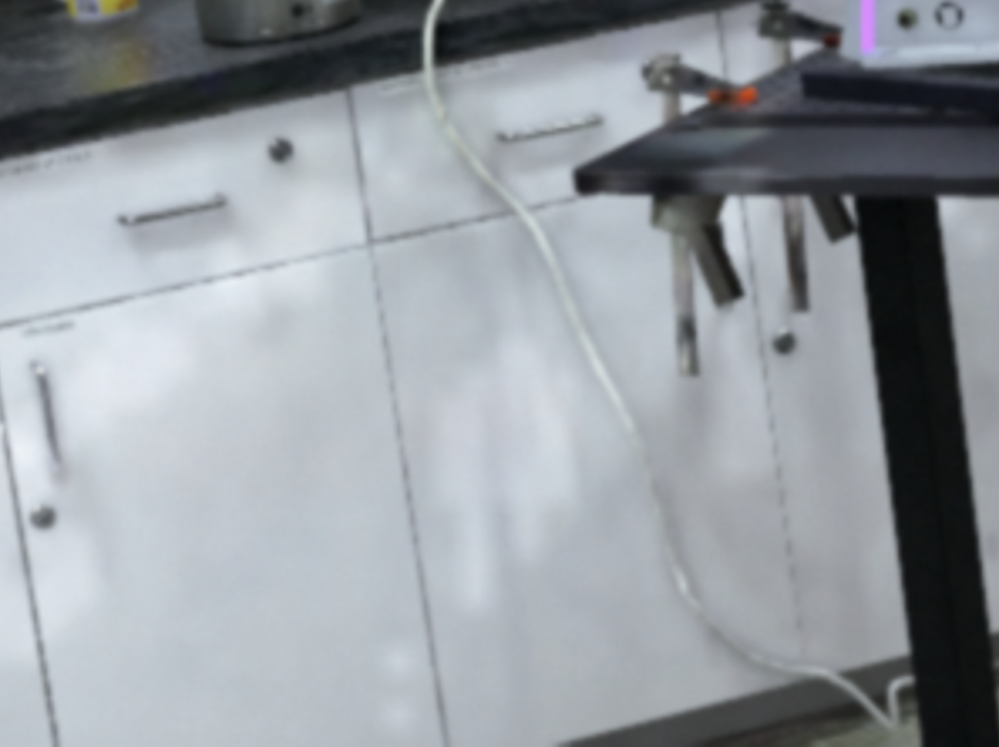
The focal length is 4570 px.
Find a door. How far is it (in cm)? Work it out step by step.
Pixel: (257, 452)
Edge pixels: (23, 554), (406, 495)
Size in pixels = √((406 − 23)² + (554 − 495)²) = 388 px
Physical size ≈ 39.3 cm
Distance = focal length × physical size ÷ size in pixels = 4570 × 39.3 ÷ 388 = 462.9 cm
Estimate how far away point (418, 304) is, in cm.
451.7
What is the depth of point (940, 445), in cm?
409.5
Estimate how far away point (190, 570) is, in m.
4.48
